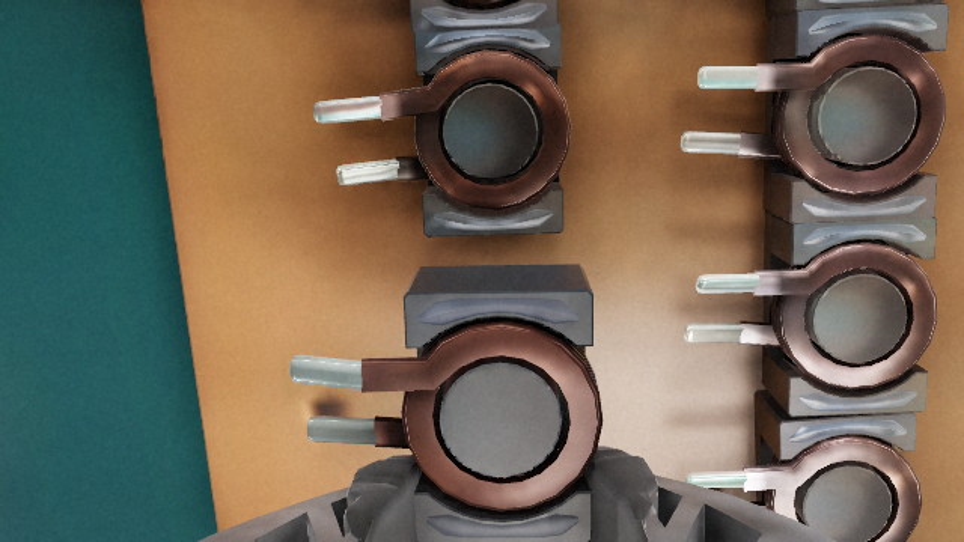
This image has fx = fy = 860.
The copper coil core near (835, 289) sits 138 mm from the camera.
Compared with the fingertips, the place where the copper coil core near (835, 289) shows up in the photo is higher.
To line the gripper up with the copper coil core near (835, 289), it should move 53 mm to the right and 25 mm up.
